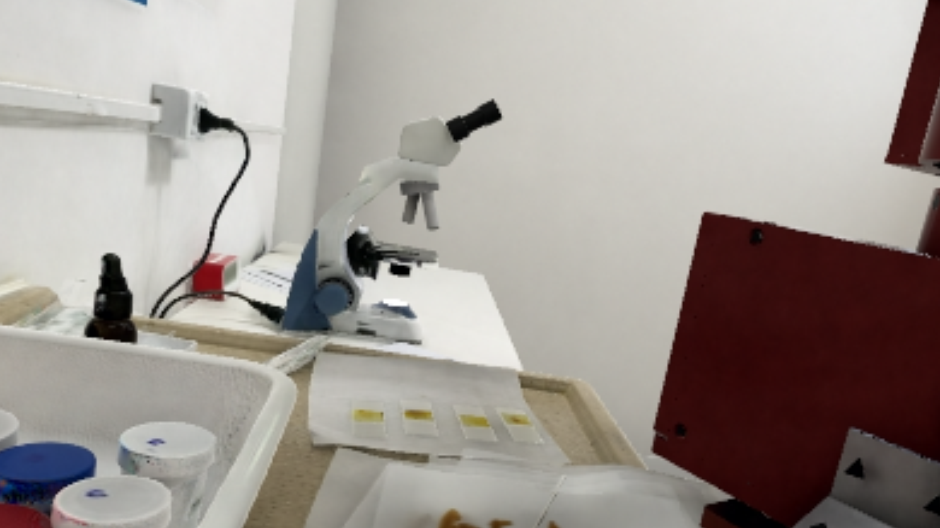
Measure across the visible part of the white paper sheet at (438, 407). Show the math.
Real size ≈ 19.4 cm
Edges: (308, 397), (534, 415)
Size in the image = √((534 - 308)² + (415 - 397)²) = 227 px
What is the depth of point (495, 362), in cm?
112.7
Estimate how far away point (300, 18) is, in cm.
178.5
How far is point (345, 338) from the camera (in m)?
1.10
